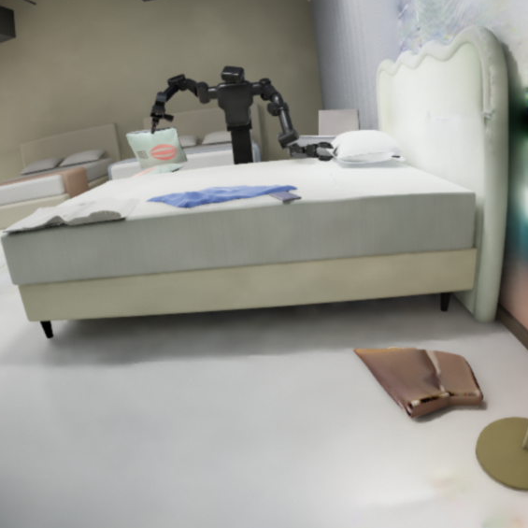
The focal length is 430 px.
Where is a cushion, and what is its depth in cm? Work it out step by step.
Position in the image: (160, 144)
Endpoints: (133, 151), (180, 143)
Apparent size = sqrt((180 - 133)^2 + (151 - 143)^2) = 48 px
Physical size ≈ 38.8 cm
Depth = focal length * physical size / apparent size = 430 * 38.8 / 48 = 347.6 cm
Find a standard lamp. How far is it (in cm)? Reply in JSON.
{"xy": [508, 440], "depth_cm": 93.2}
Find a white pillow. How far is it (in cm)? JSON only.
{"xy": [374, 143], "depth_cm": 219.1}
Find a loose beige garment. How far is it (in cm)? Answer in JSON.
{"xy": [116, 212], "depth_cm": 156.6}
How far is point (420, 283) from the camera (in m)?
1.62
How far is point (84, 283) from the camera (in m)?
1.72
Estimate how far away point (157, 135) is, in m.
3.18
